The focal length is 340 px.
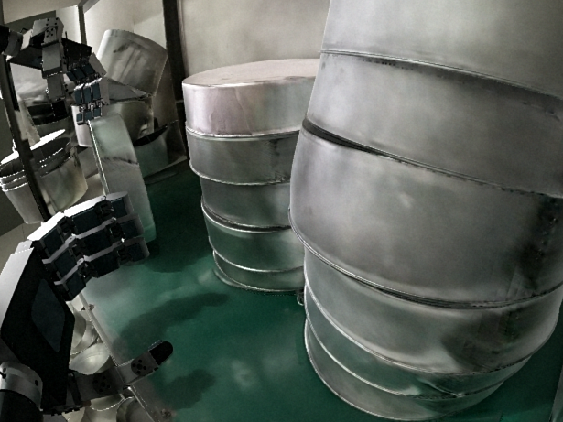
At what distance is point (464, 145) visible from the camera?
15.3 cm

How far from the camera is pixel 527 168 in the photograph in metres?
0.143

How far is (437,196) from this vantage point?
169mm

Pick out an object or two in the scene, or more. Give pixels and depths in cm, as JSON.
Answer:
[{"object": "large silver cylinder", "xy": [532, 1], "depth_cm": 10.0}]

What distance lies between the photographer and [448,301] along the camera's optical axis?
183 millimetres

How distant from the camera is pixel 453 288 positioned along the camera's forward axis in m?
0.179

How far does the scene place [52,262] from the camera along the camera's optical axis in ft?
1.089

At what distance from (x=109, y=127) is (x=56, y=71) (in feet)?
0.488

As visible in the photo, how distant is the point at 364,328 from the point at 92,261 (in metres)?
0.337

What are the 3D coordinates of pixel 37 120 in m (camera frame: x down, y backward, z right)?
(-0.288, -0.942, -0.863)

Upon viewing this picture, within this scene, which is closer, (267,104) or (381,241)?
(381,241)

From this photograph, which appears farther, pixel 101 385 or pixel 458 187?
pixel 101 385

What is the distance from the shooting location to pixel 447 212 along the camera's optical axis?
0.550 ft

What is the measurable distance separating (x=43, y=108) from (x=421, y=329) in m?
1.255

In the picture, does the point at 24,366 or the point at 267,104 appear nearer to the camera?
the point at 24,366

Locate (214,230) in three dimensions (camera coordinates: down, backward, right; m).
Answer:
(0.026, -0.457, -0.092)

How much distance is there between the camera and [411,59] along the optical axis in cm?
14.6

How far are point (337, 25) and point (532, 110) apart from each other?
0.132m
